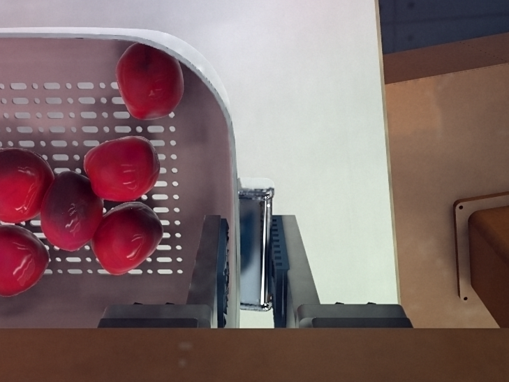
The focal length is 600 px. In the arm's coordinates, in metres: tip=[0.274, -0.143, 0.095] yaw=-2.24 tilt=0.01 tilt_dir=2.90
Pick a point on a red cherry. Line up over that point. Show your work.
Red cherry: at (82, 218)
Spot straight below the gripper: (246, 149)
Error right in the image: about -0.067 m
Error up in the image: about 0.001 m
Image right, in the arm's axes = (cos(yaw), sin(yaw)) = (cos(-2.24), sin(-2.24)) = (-0.620, -0.784)
Image up, in the arm's axes = (-sin(yaw), cos(yaw)) = (0.784, -0.620)
Move = error right * image right + error up * image up = -0.067 * (-0.620, -0.784) + 0.001 * (0.784, -0.620) = (0.042, 0.052) m
New position = tip + move = (0.274, -0.143) + (0.042, 0.052) = (0.316, -0.091) m
Distance to move = sqrt(0.042^2 + 0.052^2) = 0.067 m
Lined up before moving (within 0.02 m)? 0.067 >= 0.02, so no
